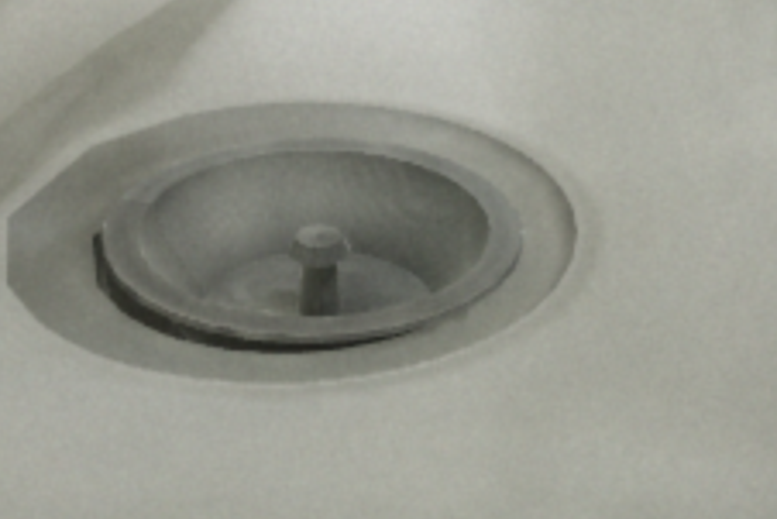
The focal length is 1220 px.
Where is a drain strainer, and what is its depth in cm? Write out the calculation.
Location: (170, 242)
Endpoints: (100, 245), (521, 245)
Span in pixels = 521 − 100 = 421 px
Actual span ≈ 7.0 cm
Depth = focal length × actual span / span in pixels = 1220 × 7.0 / 421 = 20.3 cm
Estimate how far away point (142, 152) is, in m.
0.233
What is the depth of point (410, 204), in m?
0.237
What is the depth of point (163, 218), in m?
0.217
